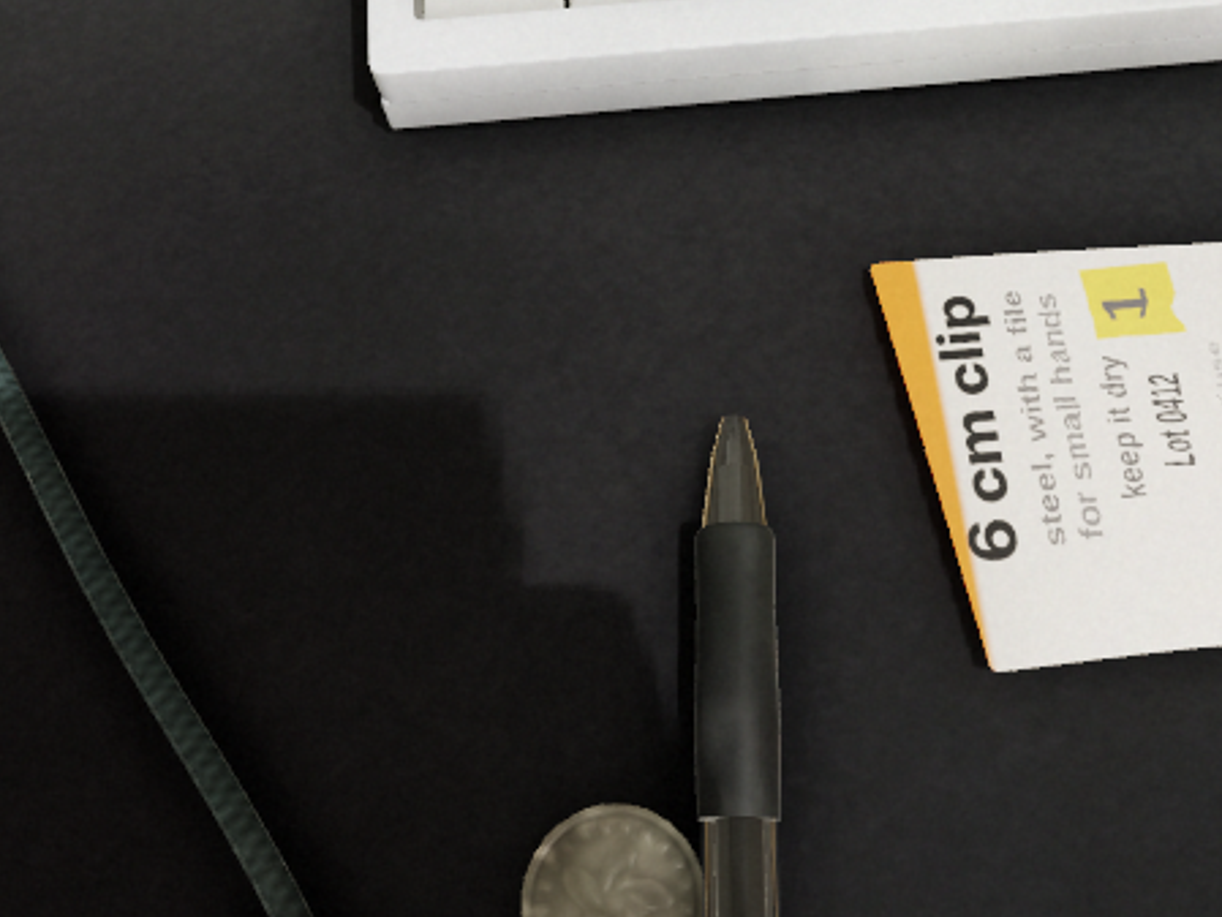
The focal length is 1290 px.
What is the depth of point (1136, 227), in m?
0.206
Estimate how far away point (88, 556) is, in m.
0.184
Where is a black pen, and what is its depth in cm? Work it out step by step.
Location: (733, 523)
Edges: (696, 669), (777, 669)
Size in the image = 777 − 696 = 81 px
Actual size ≈ 1.1 cm
Distance from the camera = focal length × actual size ÷ size in the image = 1290 × 1.1 ÷ 81 = 17.5 cm
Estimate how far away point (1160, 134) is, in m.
0.213
